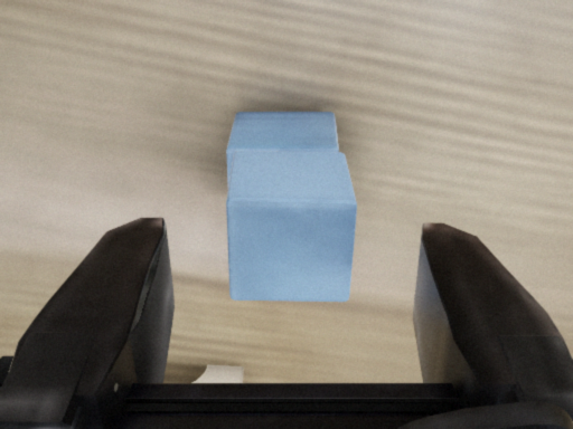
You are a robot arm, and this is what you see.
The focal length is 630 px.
Measured side to side, is the blue cube @ (296, 253) larger than 0.07 metres? -> no
What's the range from the camera to the blue cube @ (296, 253), in metres? -> Looks like 0.146 metres.
